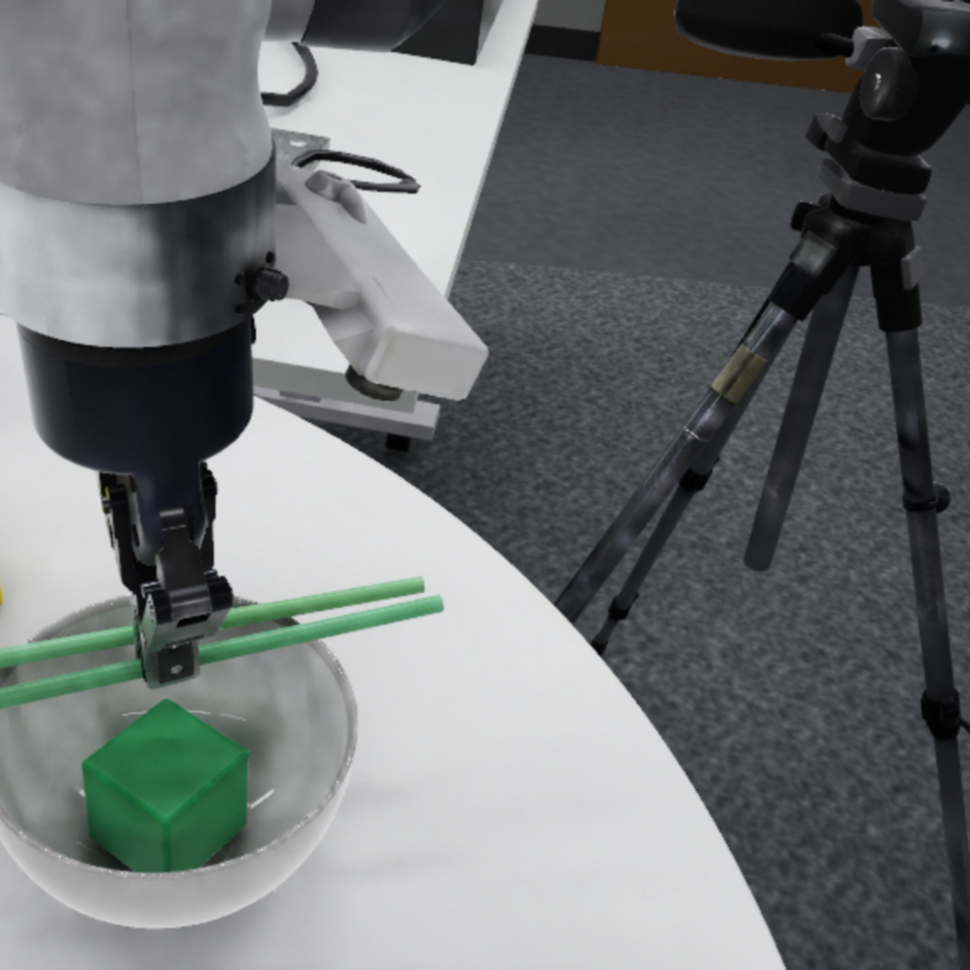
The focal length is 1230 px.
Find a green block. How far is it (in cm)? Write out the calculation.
Pixel: (192, 800)
Edge pixels: (107, 850), (222, 734)
Size in pixels = √((222 − 107)² + (850 − 734)²) = 163 px
Physical size ≈ 7.0 cm
Depth = focal length × physical size / size in pixels = 1230 × 7.0 / 163 = 52.8 cm
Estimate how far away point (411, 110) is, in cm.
132.1
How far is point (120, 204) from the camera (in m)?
0.335
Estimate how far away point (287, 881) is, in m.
0.540
